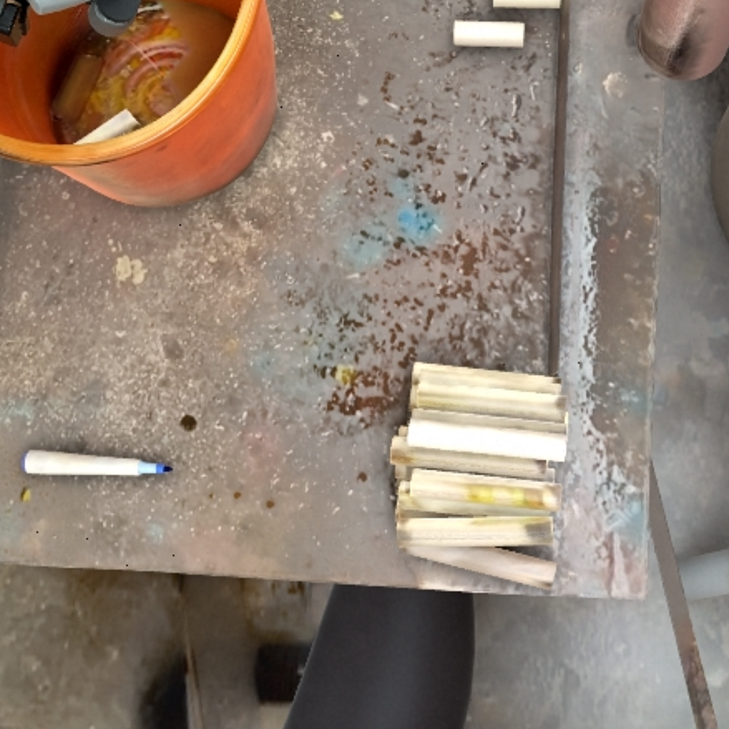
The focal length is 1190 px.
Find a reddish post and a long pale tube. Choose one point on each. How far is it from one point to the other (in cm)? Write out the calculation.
Reddish post: at (686, 2), depth ~ 97.7 cm
Long pale tube: at (527, 445), depth ~ 94.4 cm
Difference across the image ~ 38.4 cm
Depth difference = 97.7 - 94.4 = 3.3 cm
Distance = sqrt(difference across the image**2 + depth difference**2) = sqrt(38.4**2 + 3.3**2) = 38.5 cm
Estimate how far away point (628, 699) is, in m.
1.718
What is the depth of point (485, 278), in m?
1.059
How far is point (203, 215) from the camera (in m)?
1.063
